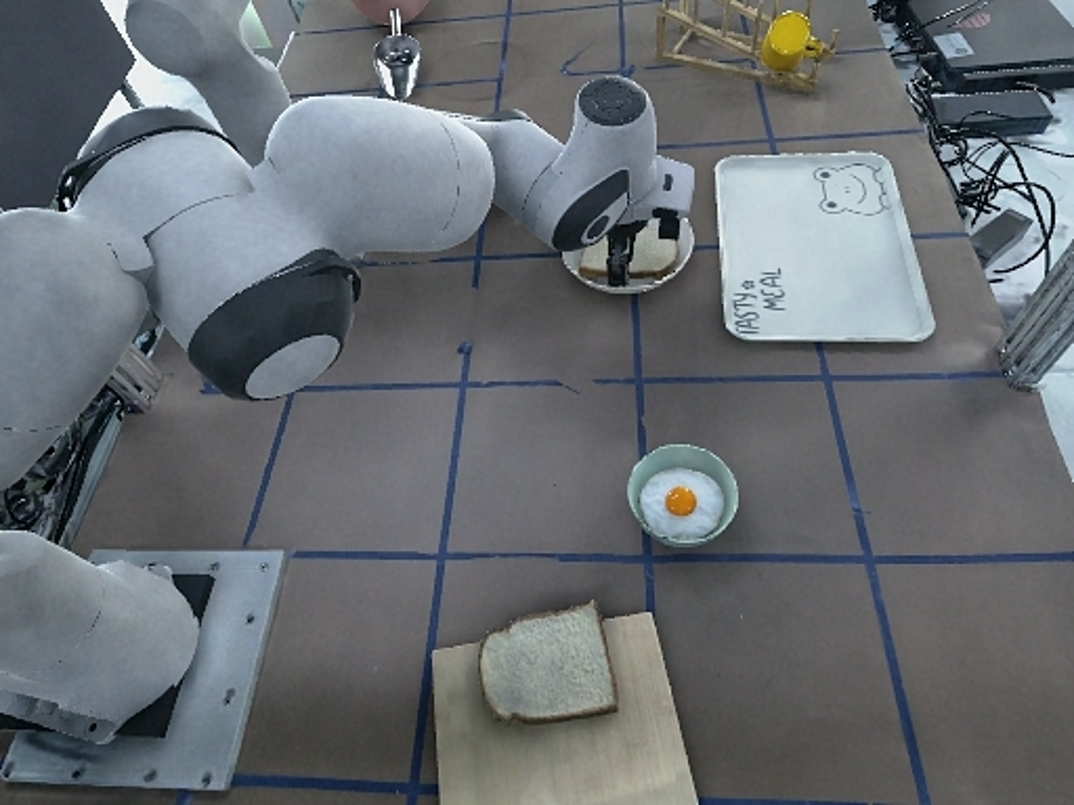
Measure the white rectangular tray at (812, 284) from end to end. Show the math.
True span ≈ 26.8 cm
Endpoints: (719, 251), (914, 245)
Span in the image = √((914 - 719)² + (251 - 245)²) = 195 px
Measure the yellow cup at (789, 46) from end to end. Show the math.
True span ≈ 8.4 cm
Endpoints: (774, 20), (799, 63)
Span in the image = √((799 - 774)² + (63 - 20)²) = 50 px
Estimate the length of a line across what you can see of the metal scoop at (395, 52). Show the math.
True span ≈ 9.1 cm
Endpoints: (373, 48), (419, 58)
Span in the image = √((419 - 373)² + (58 - 48)²) = 47 px
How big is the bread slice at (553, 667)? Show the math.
True span ≈ 13.5 cm
Endpoints: (480, 683), (610, 655)
Span in the image = √((610 - 480)² + (683 - 655)²) = 133 px
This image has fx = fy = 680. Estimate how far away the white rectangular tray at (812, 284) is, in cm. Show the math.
Depth = focal length × true span / span in the image = 680 × 26.8 / 195 = 93.5 cm
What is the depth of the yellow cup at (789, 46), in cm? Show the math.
Depth = focal length × true span / span in the image = 680 × 8.4 / 50 = 114.2 cm
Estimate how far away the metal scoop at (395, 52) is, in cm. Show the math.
Depth = focal length × true span / span in the image = 680 × 9.1 / 47 = 131.7 cm
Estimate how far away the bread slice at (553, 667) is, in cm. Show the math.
Depth = focal length × true span / span in the image = 680 × 13.5 / 133 = 69.0 cm
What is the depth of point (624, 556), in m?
0.778
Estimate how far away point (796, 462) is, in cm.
81.9
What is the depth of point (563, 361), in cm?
93.9
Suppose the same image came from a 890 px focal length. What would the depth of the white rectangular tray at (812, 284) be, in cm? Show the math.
Depth = focal length × true span / span in the image = 890 × 26.8 / 195 = 122.3 cm
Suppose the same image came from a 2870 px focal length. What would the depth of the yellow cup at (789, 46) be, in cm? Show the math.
Depth = focal length × true span / span in the image = 2870 × 8.4 / 50 = 482.2 cm
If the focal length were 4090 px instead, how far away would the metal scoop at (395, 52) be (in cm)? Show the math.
Depth = focal length × true span / span in the image = 4090 × 9.1 / 47 = 791.9 cm
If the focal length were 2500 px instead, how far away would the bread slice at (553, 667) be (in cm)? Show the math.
Depth = focal length × true span / span in the image = 2500 × 13.5 / 133 = 253.8 cm
